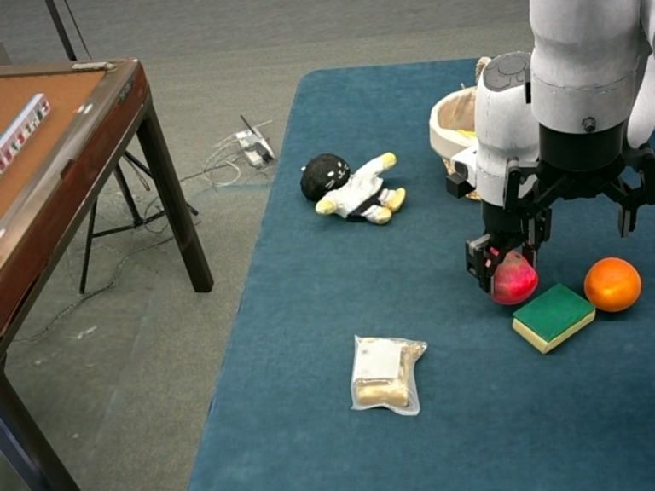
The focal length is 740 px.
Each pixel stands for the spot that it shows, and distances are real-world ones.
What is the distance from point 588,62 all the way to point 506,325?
21.63 inches

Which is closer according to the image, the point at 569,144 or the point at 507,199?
the point at 569,144

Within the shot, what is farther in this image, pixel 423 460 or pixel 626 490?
pixel 423 460

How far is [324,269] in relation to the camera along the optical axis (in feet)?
4.035

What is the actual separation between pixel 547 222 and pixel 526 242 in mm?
41

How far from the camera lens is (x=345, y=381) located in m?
1.051

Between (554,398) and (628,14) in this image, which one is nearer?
(628,14)

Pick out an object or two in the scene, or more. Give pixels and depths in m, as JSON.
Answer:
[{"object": "power strip", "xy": [258, 153], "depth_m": 2.879}, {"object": "orange", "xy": [602, 291], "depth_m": 1.037}, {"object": "bread bag", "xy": [386, 379], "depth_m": 0.987}]

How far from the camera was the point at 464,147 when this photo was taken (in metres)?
1.210

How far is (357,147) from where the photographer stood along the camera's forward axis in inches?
58.27

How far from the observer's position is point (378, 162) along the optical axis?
4.367 ft

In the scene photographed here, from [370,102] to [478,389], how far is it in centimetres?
78.4

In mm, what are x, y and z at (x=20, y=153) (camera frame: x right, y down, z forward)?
(-680, -205, 1647)

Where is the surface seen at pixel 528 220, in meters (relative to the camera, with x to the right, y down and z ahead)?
(0.209, -0.026, 0.772)

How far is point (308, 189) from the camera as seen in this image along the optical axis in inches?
52.16

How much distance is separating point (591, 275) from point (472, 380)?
22.9 cm

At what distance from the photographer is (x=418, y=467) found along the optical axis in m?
0.934

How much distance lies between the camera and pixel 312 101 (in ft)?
5.383
